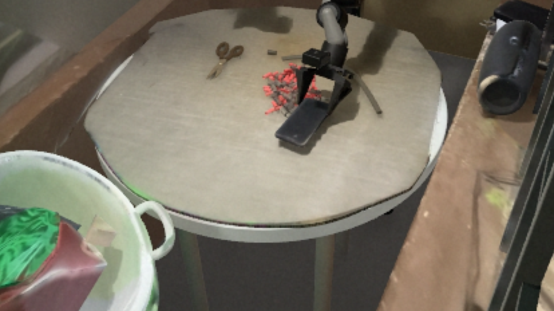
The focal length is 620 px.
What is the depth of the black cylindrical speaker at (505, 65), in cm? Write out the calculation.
Actual span ~ 9.5 cm
Endpoints: (483, 59), (535, 74)
Apparent span = sqrt((535 - 483)**2 + (74 - 59)**2) = 54 px
Depth = focal length * actual span / apparent span = 620 * 9.5 / 54 = 109.1 cm
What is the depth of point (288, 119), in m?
1.326
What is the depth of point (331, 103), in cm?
131.6
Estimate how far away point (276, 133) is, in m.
1.298
